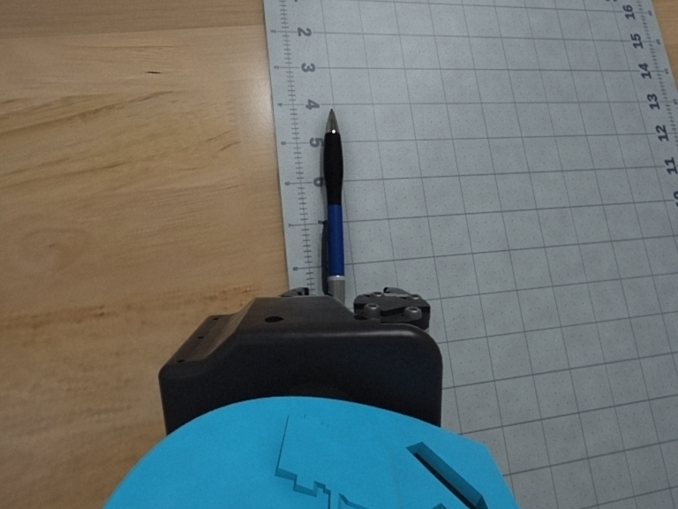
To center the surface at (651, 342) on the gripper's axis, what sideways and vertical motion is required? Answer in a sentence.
The alignment correction needed for the surface at (651, 342) in the gripper's frame is 20 cm to the right and 5 cm down.

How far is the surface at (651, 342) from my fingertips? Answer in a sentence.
The distance separating the surface at (651, 342) from the fingertips is 21 cm.

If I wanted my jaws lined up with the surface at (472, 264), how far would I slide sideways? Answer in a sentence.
Taken left-right from the claw, the surface at (472, 264) is located 8 cm to the right.

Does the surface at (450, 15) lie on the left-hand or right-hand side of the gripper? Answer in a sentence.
The side of the gripper that the surface at (450, 15) is on is the right.

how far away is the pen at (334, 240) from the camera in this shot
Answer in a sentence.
The estimated depth of the pen at (334, 240) from the camera is 21 cm.

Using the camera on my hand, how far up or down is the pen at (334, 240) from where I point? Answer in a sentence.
Relative to where the jaws point in the wrist view, the pen at (334, 240) is 2 cm up.

